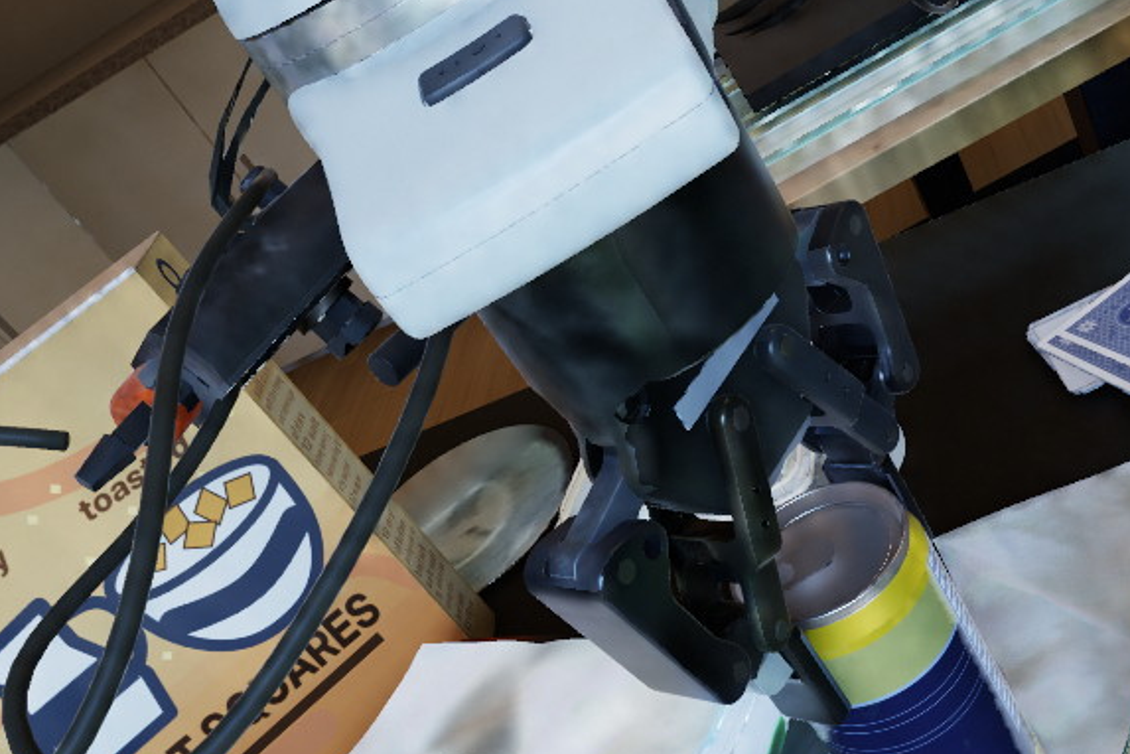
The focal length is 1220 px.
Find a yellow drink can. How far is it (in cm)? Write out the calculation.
Pixel: (841, 581)
Edges: (824, 742), (990, 653)
Size in the image = sqrt((990 - 824)**2 + (742 - 653)**2) = 188 px
True size ~ 5.5 cm
Distance from the camera = focal length * true size / size in the image = 1220 * 5.5 / 188 = 35.7 cm
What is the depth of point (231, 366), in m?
0.278
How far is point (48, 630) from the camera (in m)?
0.251
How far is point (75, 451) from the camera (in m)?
0.528
